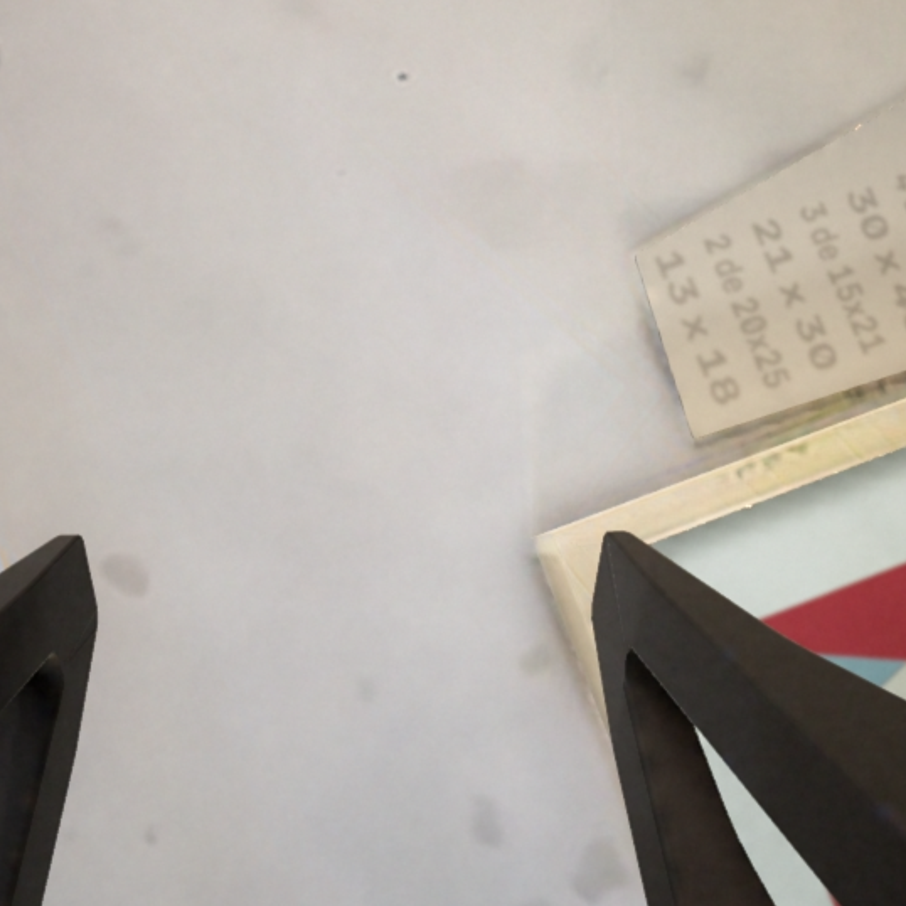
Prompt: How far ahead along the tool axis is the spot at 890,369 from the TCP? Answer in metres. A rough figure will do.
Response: About 0.11 m.

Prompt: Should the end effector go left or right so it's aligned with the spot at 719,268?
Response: Right.

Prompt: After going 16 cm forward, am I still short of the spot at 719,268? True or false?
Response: False.

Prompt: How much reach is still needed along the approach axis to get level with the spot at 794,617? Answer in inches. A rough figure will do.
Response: About 2 in.

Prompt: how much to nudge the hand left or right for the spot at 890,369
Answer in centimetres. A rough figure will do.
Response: 13 cm to the right.

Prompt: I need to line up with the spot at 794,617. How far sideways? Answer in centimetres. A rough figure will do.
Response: 9 cm to the right.

